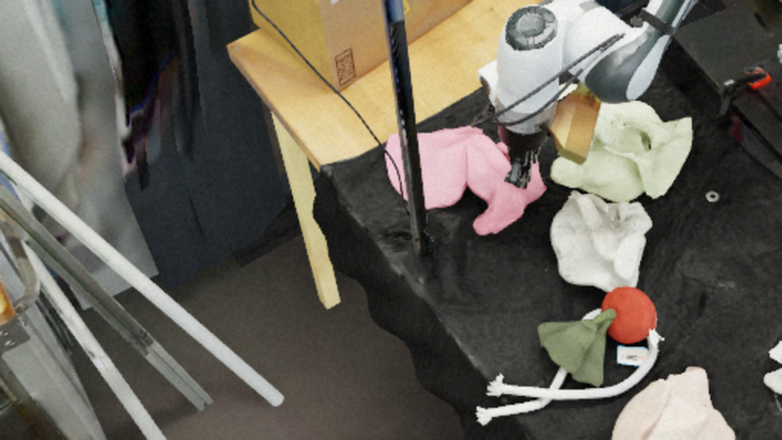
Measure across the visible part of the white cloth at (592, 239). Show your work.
Physical size ≈ 14.8 cm
Endpoints: (551, 229), (642, 252)
Size in pixels = sqrt((642 - 551)^2 + (252 - 229)^2) = 94 px
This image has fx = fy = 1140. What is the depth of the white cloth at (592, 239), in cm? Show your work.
Distance = focal length * physical size / size in pixels = 1140 * 14.8 / 94 = 179.5 cm
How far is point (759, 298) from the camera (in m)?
1.743
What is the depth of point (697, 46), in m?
2.093
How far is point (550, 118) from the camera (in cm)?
159.6
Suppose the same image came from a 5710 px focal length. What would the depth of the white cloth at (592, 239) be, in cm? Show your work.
Distance = focal length * physical size / size in pixels = 5710 * 14.8 / 94 = 899.0 cm
